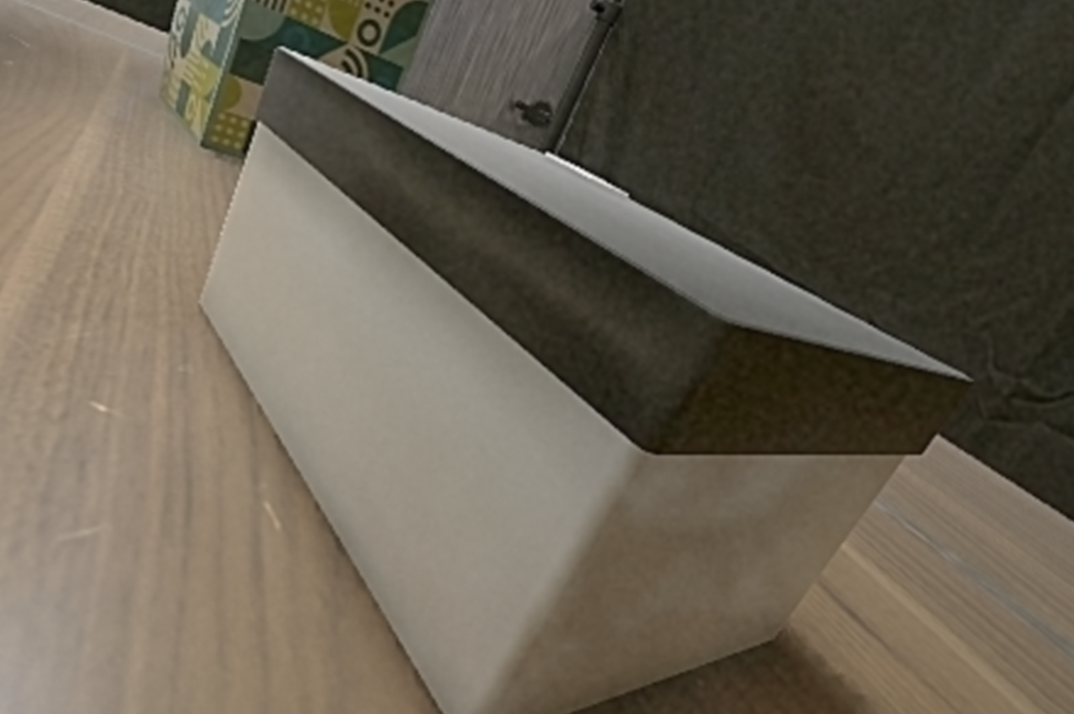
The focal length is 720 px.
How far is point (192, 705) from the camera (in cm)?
10.4
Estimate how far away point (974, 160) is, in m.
0.61
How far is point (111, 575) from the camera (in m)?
0.12
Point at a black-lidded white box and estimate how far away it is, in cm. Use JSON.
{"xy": [495, 544], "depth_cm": 11.6}
